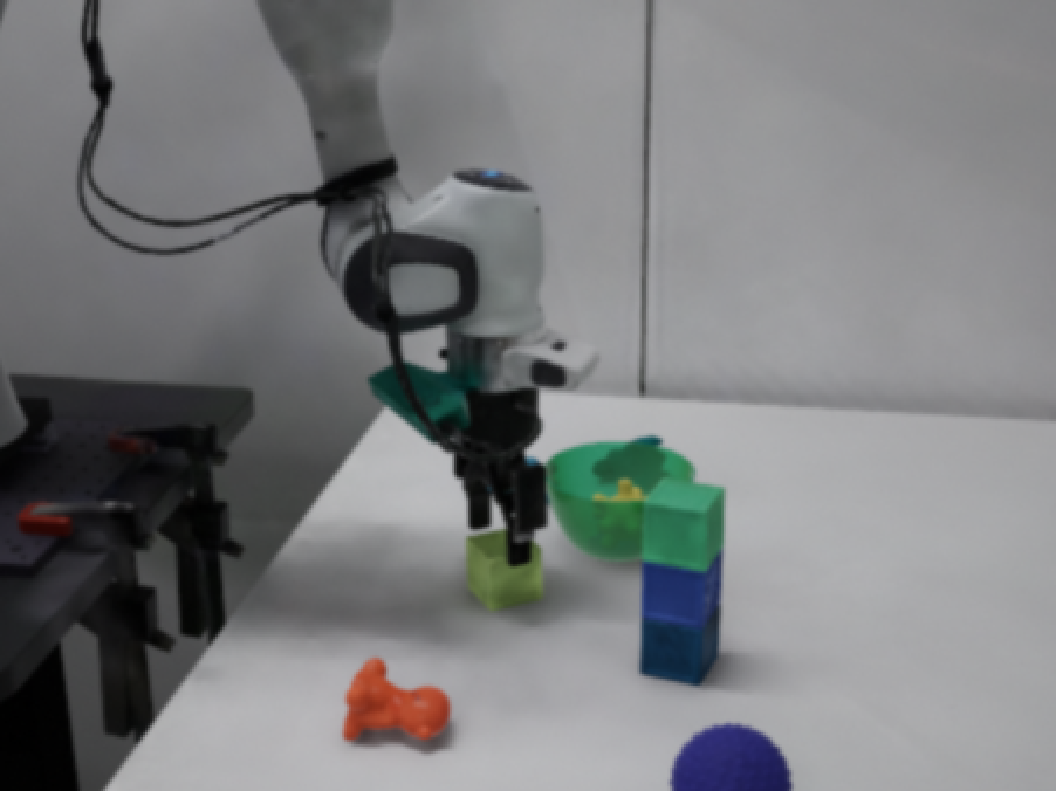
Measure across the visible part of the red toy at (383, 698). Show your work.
Physical span ≈ 8.1 cm
Edges: (344, 700), (446, 697)
Apparent span = √((446 - 344)² + (700 - 697)²) = 102 px
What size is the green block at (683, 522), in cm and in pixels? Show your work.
Physical span ≈ 7.3 cm
Edges: (680, 568), (686, 482)
Apparent span = √((686 - 680)² + (568 - 482)²) = 86 px
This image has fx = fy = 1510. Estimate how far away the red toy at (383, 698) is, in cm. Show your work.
Depth = focal length · physical span / apparent span = 1510 · 8.1 / 102 = 119.9 cm
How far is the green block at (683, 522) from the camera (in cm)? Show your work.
Depth = focal length · physical span / apparent span = 1510 · 7.3 / 86 = 128.2 cm
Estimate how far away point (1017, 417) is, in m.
1.844
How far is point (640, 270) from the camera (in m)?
1.858
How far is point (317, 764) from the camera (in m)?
1.180
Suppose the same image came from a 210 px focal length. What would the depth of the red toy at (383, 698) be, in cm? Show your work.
Depth = focal length · physical span / apparent span = 210 · 8.1 / 102 = 16.7 cm
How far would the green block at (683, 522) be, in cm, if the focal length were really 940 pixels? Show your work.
Depth = focal length · physical span / apparent span = 940 · 7.3 / 86 = 79.8 cm
